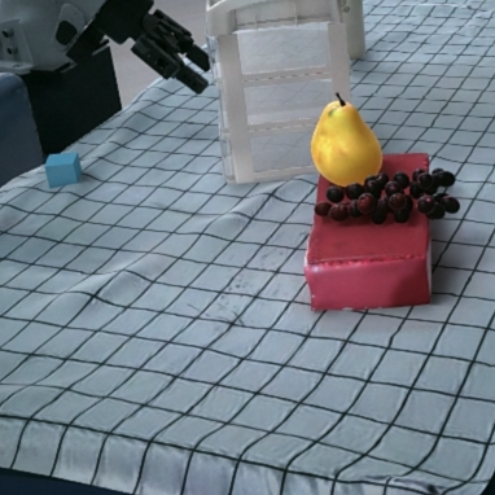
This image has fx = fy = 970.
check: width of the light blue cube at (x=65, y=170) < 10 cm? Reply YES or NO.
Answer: YES
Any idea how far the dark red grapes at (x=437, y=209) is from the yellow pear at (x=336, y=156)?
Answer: 13.1 cm
